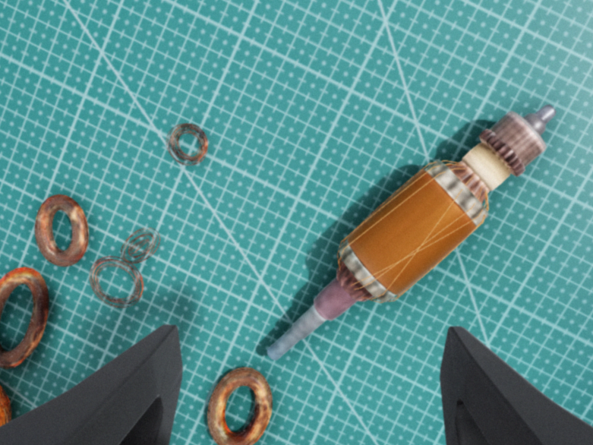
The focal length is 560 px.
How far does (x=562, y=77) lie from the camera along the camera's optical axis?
224 mm

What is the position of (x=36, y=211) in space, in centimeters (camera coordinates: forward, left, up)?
(25.9, 11.8, 0.5)

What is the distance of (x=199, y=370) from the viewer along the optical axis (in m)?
0.256

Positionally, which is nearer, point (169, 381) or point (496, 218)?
point (169, 381)

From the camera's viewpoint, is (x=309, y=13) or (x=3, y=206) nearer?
(x=309, y=13)

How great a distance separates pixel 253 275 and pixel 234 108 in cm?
7.4

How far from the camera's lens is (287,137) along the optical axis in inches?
9.62

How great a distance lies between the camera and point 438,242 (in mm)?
212

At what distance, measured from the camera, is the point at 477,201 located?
20.8cm

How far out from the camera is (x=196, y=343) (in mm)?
255

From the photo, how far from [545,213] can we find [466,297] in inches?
1.92

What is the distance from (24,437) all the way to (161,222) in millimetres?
184

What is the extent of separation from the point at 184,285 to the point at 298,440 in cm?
8.8

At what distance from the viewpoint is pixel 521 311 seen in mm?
240

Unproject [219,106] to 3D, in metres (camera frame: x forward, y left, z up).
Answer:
(0.244, 0.033, 0.050)

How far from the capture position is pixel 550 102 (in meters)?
0.226

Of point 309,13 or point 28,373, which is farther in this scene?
point 28,373

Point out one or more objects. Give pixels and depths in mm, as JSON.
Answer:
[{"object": "little copper coil", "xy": [195, 159], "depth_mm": 246}, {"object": "long copper coil", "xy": [35, 278], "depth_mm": 257}, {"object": "copper wound motor rotor", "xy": [428, 233], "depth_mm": 210}, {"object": "small copper coil", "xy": [52, 203], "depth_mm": 251}]
